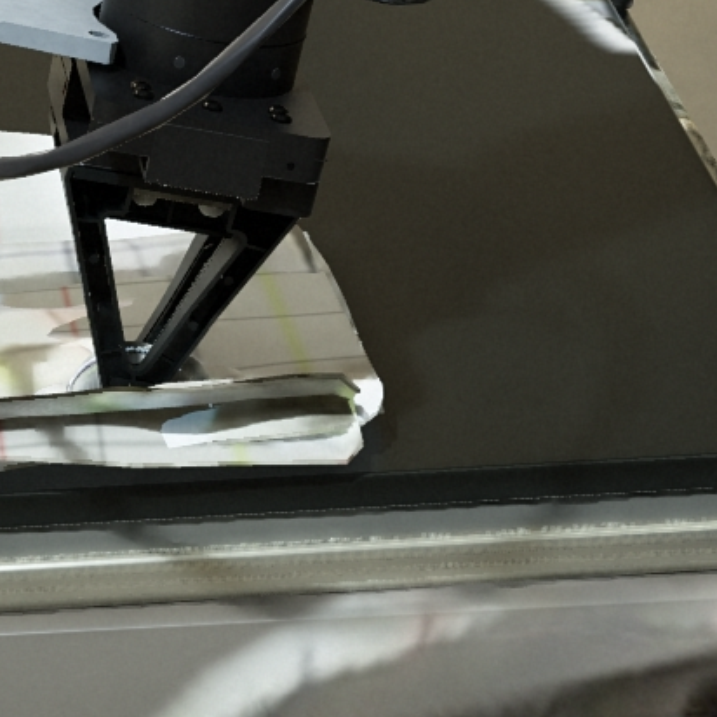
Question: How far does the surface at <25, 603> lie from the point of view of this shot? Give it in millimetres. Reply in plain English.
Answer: Around 950 mm.

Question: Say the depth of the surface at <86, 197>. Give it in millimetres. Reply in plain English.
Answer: Looks like 930 mm.

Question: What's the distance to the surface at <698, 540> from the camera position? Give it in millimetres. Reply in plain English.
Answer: Approximately 967 mm.

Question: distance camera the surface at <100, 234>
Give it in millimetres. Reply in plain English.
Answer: About 946 mm.

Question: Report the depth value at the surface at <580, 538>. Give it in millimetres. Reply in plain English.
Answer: Somewhere near 963 mm.

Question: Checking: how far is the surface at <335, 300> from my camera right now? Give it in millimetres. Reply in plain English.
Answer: 1049 mm.

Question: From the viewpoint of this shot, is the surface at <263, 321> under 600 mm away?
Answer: nope

